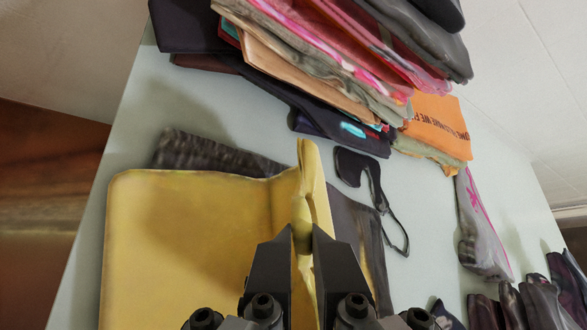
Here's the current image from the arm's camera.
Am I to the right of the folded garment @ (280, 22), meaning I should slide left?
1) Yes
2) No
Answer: 1
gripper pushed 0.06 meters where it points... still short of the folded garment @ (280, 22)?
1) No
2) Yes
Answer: 2
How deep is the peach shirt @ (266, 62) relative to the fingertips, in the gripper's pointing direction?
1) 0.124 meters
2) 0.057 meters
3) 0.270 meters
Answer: 1
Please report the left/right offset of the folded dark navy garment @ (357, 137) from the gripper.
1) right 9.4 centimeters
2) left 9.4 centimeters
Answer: 1
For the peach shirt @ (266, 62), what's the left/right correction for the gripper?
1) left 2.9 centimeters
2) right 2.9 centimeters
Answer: 1
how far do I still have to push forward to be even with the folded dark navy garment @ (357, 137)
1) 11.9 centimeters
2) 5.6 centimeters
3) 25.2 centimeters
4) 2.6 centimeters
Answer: 3
